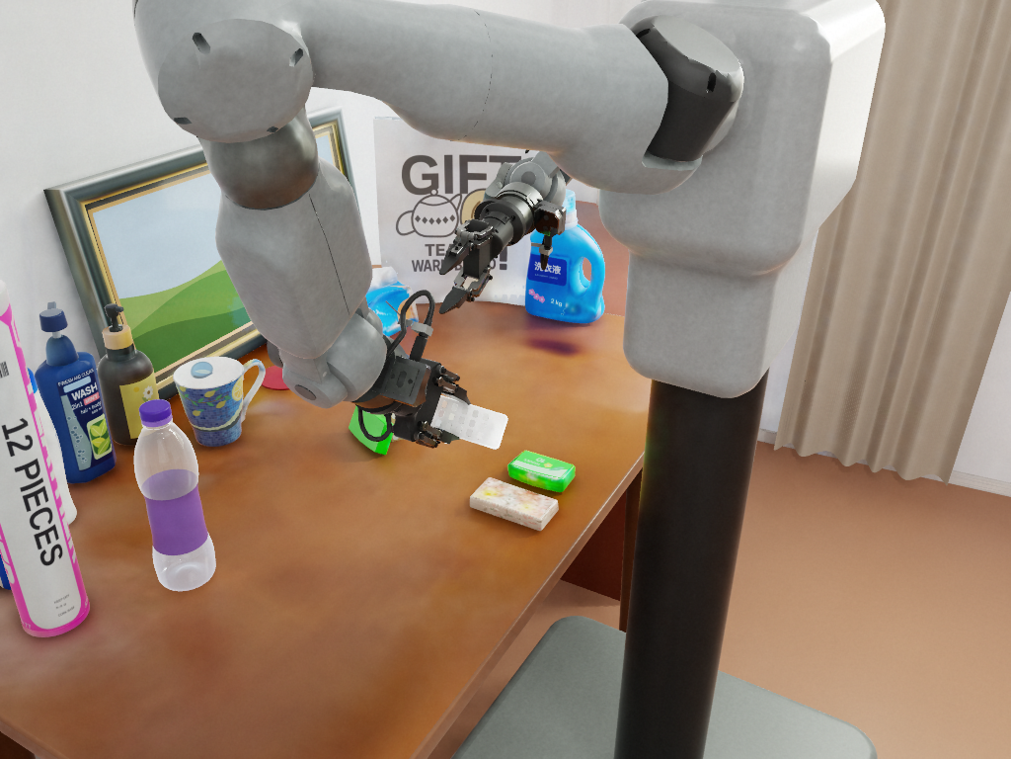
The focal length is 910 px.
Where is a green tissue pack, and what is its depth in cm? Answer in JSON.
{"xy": [536, 475], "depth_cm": 120.8}
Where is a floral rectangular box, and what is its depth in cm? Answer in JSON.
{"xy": [492, 493], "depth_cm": 117.2}
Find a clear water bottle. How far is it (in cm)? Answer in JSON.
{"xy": [186, 564], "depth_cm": 100.7}
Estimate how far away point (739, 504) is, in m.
1.08
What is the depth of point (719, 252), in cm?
82.1
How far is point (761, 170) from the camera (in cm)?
76.8
